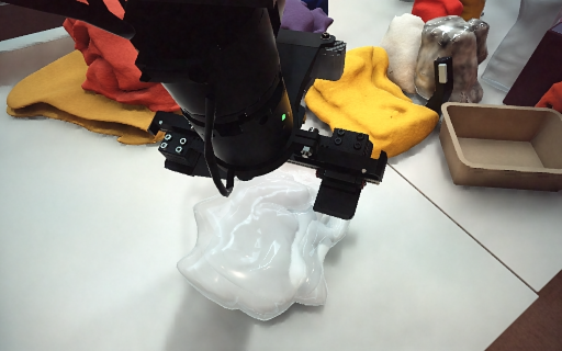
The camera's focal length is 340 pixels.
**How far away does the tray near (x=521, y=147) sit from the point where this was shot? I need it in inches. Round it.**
~17 inches

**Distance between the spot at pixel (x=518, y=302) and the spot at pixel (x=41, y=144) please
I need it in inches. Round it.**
~21 inches

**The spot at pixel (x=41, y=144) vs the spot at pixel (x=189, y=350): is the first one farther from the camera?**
Yes

